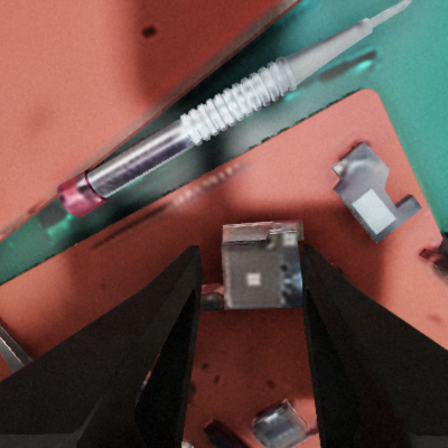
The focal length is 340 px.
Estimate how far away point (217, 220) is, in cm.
12.1
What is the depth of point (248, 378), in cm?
13.7
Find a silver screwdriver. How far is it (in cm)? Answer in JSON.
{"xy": [148, 151], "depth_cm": 10.9}
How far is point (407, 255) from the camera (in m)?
0.12
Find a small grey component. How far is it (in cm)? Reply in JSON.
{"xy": [287, 435], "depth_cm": 13.9}
